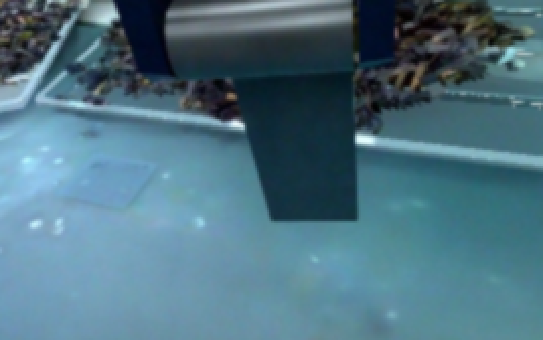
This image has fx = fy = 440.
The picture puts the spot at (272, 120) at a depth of 9 cm.
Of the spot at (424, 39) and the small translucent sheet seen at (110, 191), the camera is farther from the spot at (424, 39).
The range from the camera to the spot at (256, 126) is 9 cm.
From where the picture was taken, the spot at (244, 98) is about 8 cm away.
